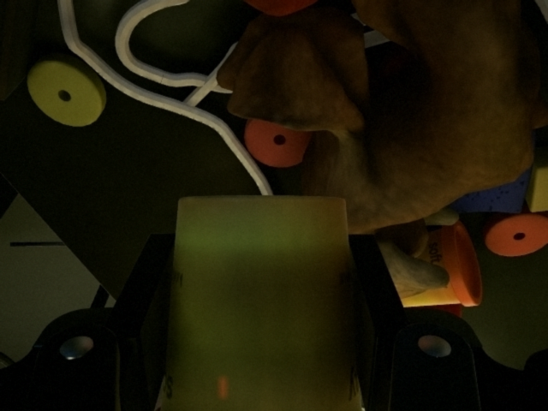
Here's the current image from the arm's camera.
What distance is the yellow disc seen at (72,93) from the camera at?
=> 24.3 centimetres
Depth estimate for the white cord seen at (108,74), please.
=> 22.7 centimetres
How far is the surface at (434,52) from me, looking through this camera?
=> 16.7 centimetres
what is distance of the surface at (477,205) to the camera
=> 26.3 centimetres
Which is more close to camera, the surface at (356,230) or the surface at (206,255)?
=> the surface at (206,255)
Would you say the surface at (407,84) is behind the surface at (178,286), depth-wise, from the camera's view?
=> yes
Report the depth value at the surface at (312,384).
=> 9.1 centimetres
